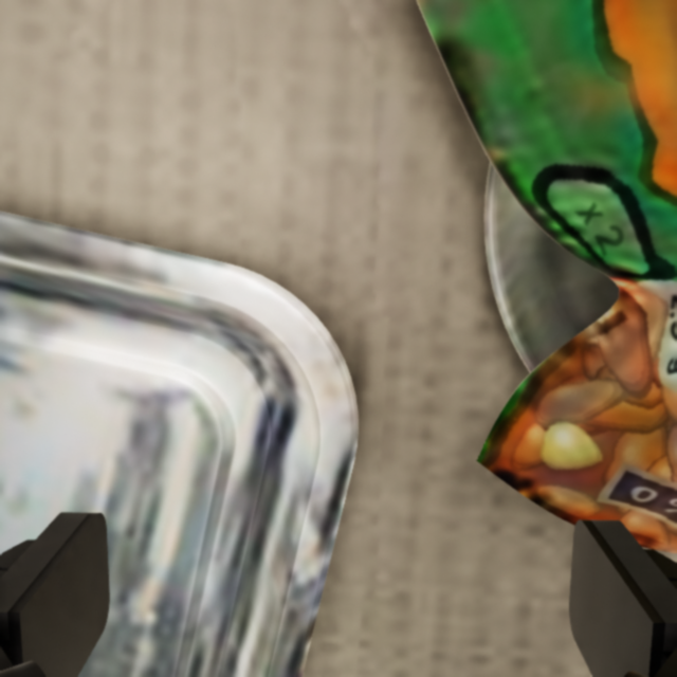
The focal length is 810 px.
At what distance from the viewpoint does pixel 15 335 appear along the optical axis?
221 millimetres

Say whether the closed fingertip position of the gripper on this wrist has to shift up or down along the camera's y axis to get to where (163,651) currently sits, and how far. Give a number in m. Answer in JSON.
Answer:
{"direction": "down", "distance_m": 0.051}

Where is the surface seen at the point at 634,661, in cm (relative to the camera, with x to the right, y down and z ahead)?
(4.1, 4.5, 11.2)

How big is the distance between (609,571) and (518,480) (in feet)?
0.220

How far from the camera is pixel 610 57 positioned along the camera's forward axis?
0.160 metres

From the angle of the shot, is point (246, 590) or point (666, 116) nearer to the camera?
point (666, 116)

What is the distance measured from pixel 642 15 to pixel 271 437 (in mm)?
137

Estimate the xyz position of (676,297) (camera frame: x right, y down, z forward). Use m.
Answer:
(0.075, -0.009, 0.180)

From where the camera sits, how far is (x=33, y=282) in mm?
214

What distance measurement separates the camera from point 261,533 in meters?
0.228

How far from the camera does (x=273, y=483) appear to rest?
225 millimetres

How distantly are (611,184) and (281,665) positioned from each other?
0.149m

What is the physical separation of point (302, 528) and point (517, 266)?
0.088 meters

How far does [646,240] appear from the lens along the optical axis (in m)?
0.174

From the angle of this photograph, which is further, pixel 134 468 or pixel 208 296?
pixel 134 468

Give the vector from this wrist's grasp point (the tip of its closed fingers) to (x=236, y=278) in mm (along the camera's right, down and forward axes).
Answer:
(-26, -55, 53)

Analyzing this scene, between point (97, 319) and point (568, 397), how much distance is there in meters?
0.125

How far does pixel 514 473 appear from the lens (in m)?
0.189

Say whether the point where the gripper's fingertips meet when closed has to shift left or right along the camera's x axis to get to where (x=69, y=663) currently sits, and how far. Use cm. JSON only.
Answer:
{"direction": "left", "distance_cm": 4.2}

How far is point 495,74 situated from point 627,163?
3.2 cm

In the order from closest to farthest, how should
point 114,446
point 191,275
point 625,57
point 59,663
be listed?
point 59,663 → point 625,57 → point 191,275 → point 114,446

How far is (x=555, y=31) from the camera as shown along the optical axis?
15.8 centimetres

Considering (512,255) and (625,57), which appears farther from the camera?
(512,255)

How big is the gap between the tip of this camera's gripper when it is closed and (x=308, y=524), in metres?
0.064

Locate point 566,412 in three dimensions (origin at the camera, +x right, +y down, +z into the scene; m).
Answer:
(0.051, 0.016, 0.181)

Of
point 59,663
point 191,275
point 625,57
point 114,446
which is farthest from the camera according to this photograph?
point 114,446

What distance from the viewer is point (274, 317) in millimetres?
203
